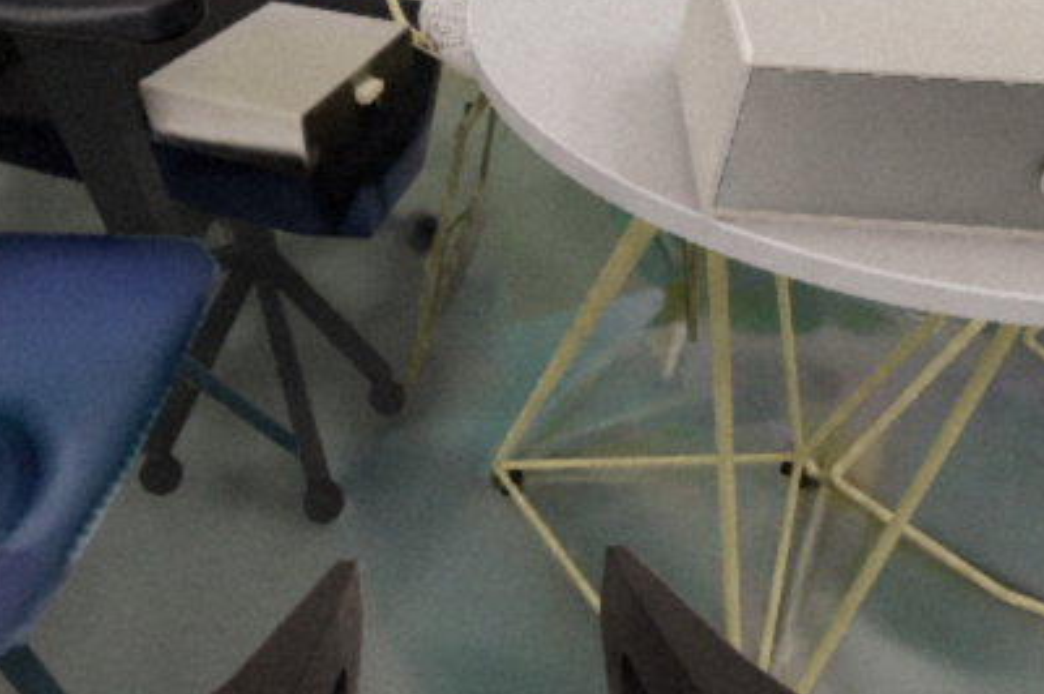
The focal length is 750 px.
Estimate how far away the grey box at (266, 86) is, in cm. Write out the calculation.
Actual span ≈ 23.3 cm
Edge pixels: (159, 68), (385, 106)
Apparent span = √((385 - 159)² + (106 - 68)²) = 229 px
Distance from the camera = focal length × actual span / apparent span = 750 × 23.3 / 229 = 76.3 cm
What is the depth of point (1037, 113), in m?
0.271
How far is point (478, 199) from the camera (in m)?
1.415
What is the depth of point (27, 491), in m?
0.512
